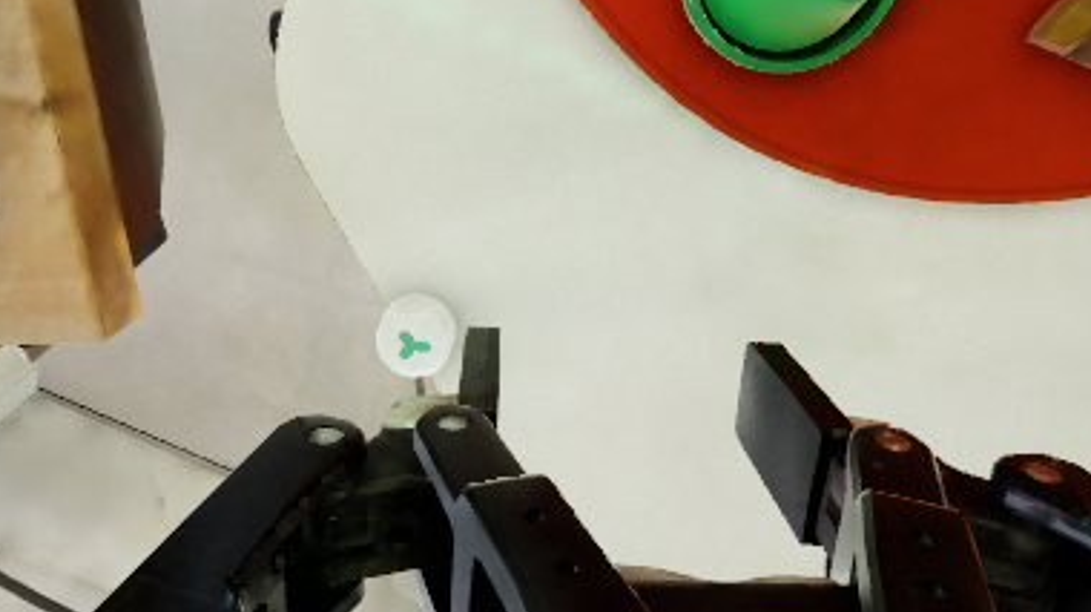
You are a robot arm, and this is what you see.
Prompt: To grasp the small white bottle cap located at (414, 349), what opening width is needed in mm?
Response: about 30 mm

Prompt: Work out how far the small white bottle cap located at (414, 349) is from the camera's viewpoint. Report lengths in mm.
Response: about 318 mm

